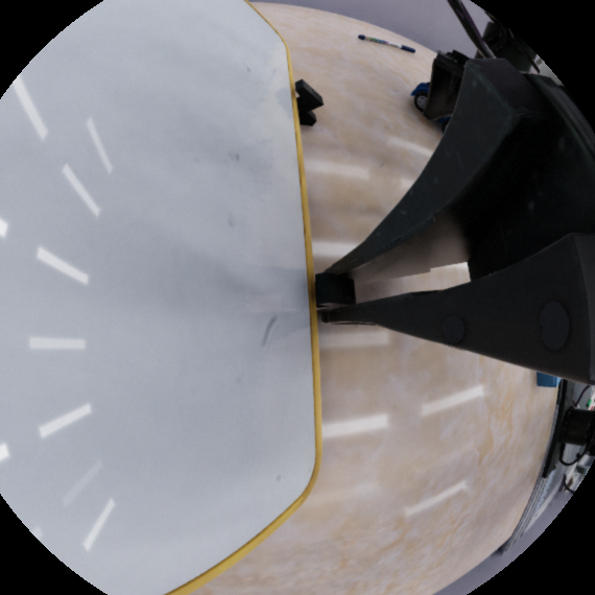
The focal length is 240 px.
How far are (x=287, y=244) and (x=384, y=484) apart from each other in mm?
175

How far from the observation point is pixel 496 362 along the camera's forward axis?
0.544 feet

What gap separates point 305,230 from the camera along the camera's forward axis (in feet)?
0.361

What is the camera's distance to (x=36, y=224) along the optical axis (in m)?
0.022

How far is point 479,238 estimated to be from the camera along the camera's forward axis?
0.243 feet

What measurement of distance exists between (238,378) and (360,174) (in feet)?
0.536

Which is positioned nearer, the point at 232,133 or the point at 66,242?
the point at 66,242

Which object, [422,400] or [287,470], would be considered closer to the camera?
[287,470]

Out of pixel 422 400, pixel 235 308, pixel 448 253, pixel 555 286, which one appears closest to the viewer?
pixel 555 286

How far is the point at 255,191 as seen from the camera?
0.081m

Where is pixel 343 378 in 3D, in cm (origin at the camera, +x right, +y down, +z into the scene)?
(2.8, 4.8, 13.5)

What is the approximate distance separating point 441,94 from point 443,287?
0.708 ft

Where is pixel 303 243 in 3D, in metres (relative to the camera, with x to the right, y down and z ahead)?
(0.003, -0.025, 0.108)

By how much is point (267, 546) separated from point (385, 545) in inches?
4.27

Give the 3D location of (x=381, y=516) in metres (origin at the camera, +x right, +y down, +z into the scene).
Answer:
(0.068, 0.171, 0.125)

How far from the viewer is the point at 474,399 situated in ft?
0.508

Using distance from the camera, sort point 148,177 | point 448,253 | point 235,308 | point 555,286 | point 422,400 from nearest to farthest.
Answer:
point 555,286, point 148,177, point 235,308, point 448,253, point 422,400

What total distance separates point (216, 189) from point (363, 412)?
0.466 feet

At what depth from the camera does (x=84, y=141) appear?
0.093ft

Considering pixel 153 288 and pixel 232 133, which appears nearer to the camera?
pixel 153 288

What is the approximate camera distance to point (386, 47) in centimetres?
23.8

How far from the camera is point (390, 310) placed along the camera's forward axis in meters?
0.079

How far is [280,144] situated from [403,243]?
0.077 metres
